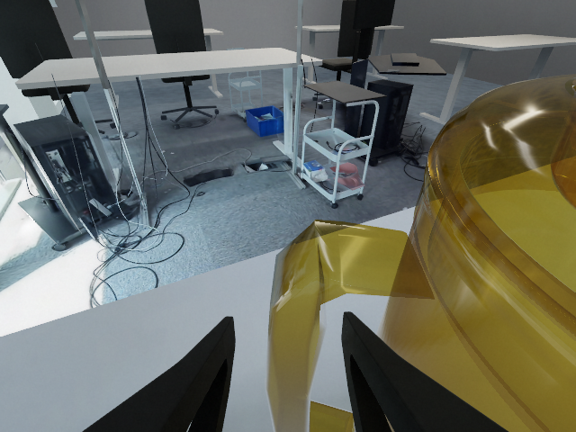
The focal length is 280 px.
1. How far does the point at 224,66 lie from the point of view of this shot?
It's roughly 161.8 centimetres from the lens.
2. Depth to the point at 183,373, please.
The camera is 6.9 centimetres from the point at 183,373.
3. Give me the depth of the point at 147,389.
It's 6.3 centimetres away.
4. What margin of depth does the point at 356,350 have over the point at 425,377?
The point at 356,350 is farther by 2.3 centimetres.
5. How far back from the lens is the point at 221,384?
Somewhere near 9.3 centimetres.
